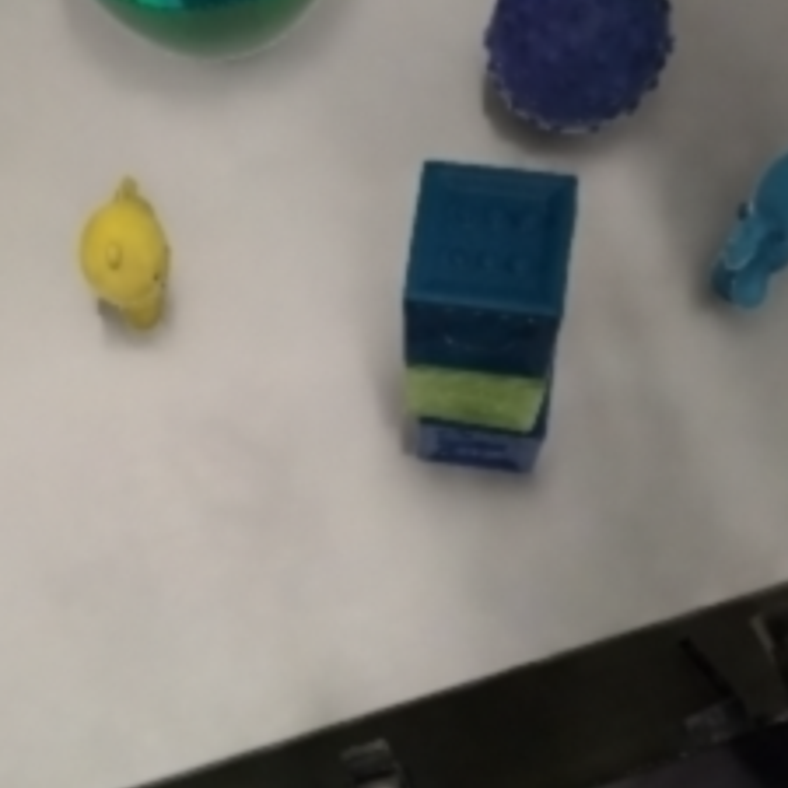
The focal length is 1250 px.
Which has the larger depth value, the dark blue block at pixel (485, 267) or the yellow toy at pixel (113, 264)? The yellow toy.
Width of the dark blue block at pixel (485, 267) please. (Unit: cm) 5.3 cm.
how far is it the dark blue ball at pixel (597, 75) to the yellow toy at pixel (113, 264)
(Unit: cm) 22.8 cm.
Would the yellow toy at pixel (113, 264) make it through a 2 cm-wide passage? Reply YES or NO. NO.
